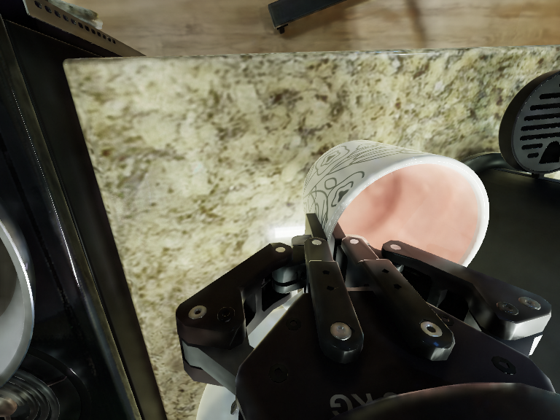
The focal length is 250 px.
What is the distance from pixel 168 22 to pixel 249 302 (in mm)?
1197

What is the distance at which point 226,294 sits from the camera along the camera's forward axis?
3.54 inches

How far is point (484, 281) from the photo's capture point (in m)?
0.097

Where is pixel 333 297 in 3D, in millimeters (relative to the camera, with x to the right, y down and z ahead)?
(17, 28, 83)

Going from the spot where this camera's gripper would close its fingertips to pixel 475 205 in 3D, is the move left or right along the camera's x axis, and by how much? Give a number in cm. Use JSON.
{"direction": "right", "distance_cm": 9.0}

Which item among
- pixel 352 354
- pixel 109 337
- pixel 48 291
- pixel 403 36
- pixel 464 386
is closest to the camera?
pixel 464 386

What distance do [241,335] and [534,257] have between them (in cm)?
25.7

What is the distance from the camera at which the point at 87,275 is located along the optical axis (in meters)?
0.262

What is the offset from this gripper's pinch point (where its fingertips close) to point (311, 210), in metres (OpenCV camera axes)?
(-0.004, -0.011, 0.004)

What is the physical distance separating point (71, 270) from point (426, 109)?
407 millimetres

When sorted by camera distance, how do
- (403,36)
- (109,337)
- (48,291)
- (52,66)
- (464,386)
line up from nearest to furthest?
(464,386) → (52,66) → (48,291) → (109,337) → (403,36)

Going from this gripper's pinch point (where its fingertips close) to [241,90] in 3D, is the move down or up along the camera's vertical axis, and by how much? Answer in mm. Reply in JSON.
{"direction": "up", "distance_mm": 135}

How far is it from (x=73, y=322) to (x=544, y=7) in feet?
5.831

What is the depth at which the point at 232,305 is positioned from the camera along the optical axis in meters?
0.085

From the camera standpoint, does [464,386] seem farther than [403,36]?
No

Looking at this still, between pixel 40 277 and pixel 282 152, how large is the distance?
27.7cm

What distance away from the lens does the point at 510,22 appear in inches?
41.11

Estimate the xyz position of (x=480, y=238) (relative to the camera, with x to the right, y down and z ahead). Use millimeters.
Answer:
(121, 17, 153)

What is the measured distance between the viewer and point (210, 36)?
3.208 feet

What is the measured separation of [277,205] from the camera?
308 mm

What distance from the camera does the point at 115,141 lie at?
0.270m

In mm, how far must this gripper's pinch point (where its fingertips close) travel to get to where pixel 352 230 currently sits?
83

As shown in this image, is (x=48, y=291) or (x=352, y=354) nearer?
(x=352, y=354)

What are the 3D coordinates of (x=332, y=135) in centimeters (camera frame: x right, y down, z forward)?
(5.9, -8.4, 28.5)

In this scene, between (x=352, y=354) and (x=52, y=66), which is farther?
(x=52, y=66)

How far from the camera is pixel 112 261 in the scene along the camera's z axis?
31.0 cm

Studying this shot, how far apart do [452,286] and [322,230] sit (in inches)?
2.50
